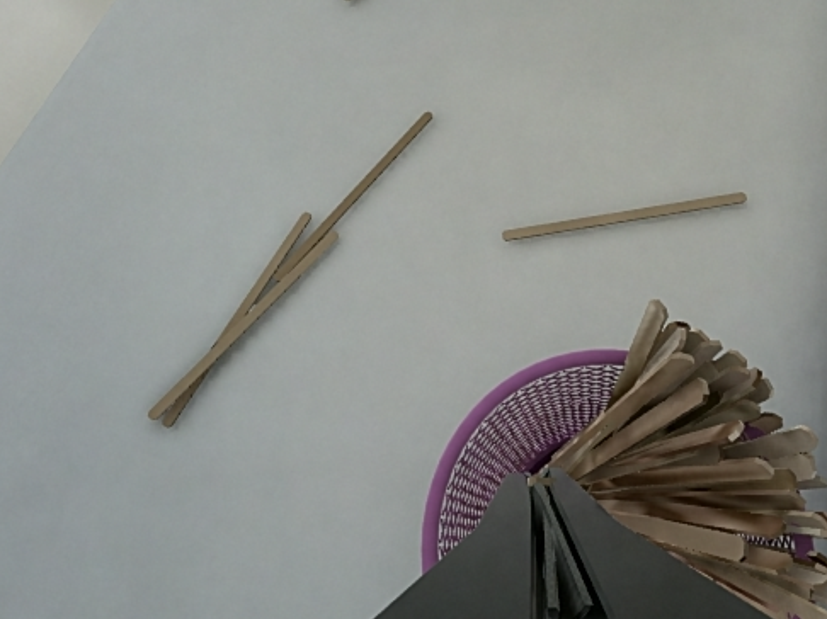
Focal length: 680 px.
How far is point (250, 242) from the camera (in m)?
0.321
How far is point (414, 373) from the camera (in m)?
0.285
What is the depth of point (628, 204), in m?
0.307
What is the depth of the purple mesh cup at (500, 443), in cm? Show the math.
Real span ≈ 6.1 cm
Opposite edges: (423, 519), (599, 348)
Span in pixels = √((599 − 423)² + (519 − 348)²) = 245 px
Distance from the camera = focal length × real span / span in pixels = 680 × 6.1 / 245 = 16.9 cm
